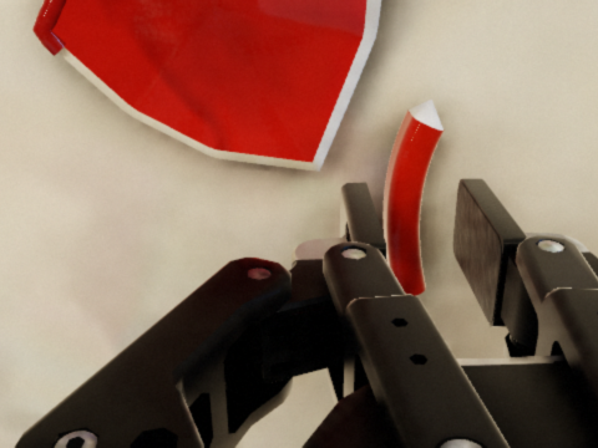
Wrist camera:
Between the small red mug shard at (396, 200) and the surface at (247, 42), what's the distance? Answer: Roughly 5.6 centimetres.
Taking the small red mug shard at (396, 200) as the reference, how far behind it is the surface at (13, 371) in depth? Answer: Roughly 3.5 centimetres.
Please compute the straight-line distance between the surface at (13, 371) and the surface at (567, 248). Answer: Roughly 16.9 centimetres.
